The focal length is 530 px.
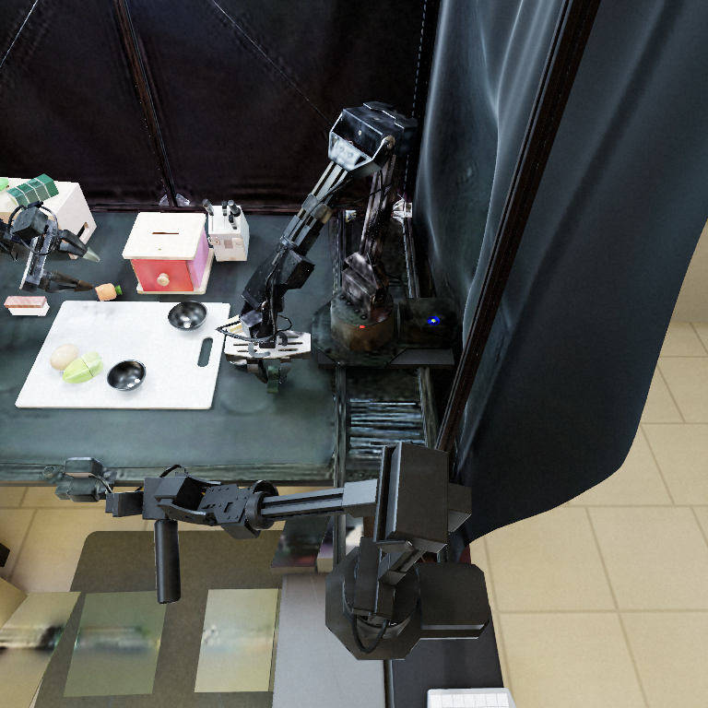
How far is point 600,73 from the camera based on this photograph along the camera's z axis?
0.444 meters

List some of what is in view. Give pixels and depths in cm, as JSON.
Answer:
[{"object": "green star fruit", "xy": [79, 371], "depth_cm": 99.7}, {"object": "wooden box", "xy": [182, 241], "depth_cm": 113.7}, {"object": "dark bowl", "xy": [190, 316], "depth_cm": 113.4}]

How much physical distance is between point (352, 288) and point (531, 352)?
47.8cm

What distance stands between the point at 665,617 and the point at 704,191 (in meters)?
1.590

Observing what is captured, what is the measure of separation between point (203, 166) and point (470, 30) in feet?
2.431

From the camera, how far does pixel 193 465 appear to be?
3.036ft

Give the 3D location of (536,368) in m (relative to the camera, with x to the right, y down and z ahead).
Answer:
(0.206, 0.016, 0.598)

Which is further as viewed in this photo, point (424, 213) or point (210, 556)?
point (210, 556)

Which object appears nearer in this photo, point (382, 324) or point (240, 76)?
point (382, 324)

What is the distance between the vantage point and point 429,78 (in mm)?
1150

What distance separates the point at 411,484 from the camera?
0.491m

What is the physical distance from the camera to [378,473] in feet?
3.034

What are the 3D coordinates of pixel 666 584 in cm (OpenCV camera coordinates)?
(91.9, 67.8, 156.1)

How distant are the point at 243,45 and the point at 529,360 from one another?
0.913m

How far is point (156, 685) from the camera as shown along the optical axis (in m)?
1.358

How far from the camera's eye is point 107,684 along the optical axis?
4.442ft

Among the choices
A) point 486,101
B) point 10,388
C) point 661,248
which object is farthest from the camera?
point 10,388

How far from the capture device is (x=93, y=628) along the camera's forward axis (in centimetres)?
143.4
